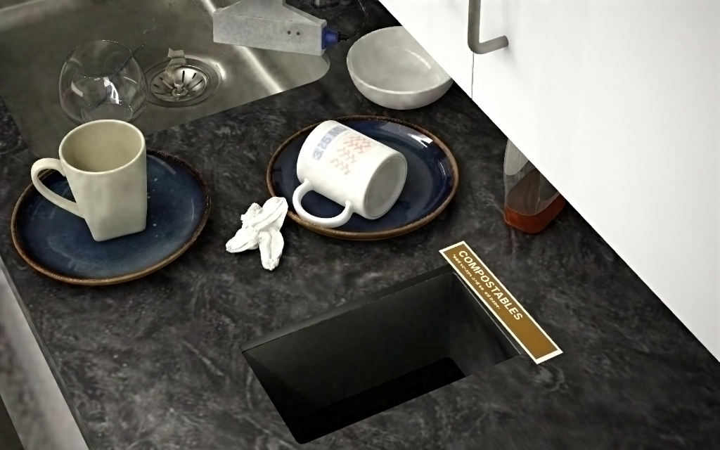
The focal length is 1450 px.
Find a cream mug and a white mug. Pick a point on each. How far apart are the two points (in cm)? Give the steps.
Cream mug: pixel (112, 209), depth ≈ 155.4 cm
White mug: pixel (332, 159), depth ≈ 158.7 cm
Gap in the image plane ≈ 24.1 cm
Depth gap = 158.7 - 155.4 = 3.3 cm
Straight-line distance = √(gap in the image plane² + depth gap²) = √(24.1² + 3.3²) = 24.3 cm
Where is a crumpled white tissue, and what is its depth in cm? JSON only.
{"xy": [273, 214], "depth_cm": 159.1}
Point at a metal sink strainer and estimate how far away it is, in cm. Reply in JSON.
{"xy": [183, 89], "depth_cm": 208.0}
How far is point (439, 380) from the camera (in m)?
1.877
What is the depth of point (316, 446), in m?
1.396
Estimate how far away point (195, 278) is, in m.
1.567
